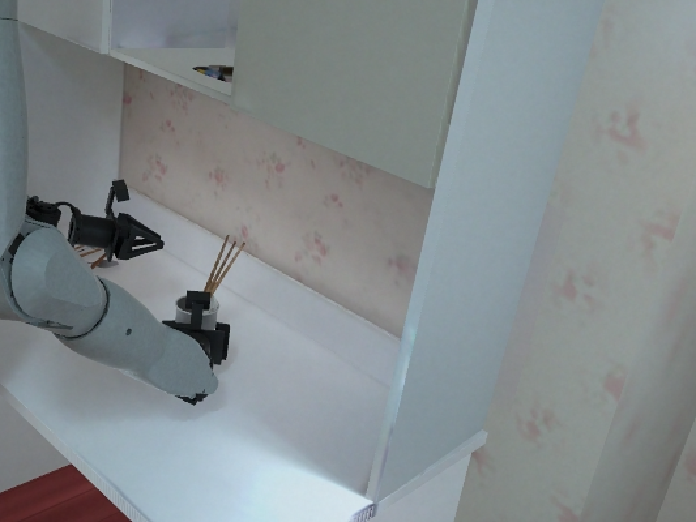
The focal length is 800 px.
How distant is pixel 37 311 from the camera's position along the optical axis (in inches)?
36.76

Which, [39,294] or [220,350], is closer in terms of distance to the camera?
[39,294]

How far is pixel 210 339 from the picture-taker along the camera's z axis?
1.448m

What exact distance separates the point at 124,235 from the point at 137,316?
0.417 meters

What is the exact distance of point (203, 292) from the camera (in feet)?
4.662

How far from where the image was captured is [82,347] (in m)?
1.058

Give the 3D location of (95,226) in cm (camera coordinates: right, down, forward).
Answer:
(-45.9, -6.3, 146.4)

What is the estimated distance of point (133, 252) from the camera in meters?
1.505

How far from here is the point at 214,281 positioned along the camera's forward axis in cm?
152.2

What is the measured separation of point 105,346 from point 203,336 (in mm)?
376

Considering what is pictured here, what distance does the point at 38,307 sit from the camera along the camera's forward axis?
3.052ft

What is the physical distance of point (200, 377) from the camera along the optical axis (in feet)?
4.183

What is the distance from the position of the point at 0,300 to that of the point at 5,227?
8.9 cm

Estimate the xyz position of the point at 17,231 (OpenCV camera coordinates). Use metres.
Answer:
(-0.371, -0.033, 0.907)

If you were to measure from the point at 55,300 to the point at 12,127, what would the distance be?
0.672ft

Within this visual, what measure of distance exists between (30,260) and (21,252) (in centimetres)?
1.3

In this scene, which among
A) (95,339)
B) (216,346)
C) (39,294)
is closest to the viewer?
(39,294)

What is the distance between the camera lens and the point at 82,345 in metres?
1.052

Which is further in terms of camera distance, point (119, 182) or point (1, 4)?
point (119, 182)

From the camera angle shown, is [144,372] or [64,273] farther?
[144,372]

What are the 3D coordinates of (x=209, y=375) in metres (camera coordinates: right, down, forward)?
(-0.224, 0.184, 1.296)

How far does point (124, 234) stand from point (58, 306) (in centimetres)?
54.3

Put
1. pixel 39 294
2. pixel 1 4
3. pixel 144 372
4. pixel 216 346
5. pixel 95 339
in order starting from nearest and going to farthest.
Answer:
1. pixel 1 4
2. pixel 39 294
3. pixel 95 339
4. pixel 144 372
5. pixel 216 346
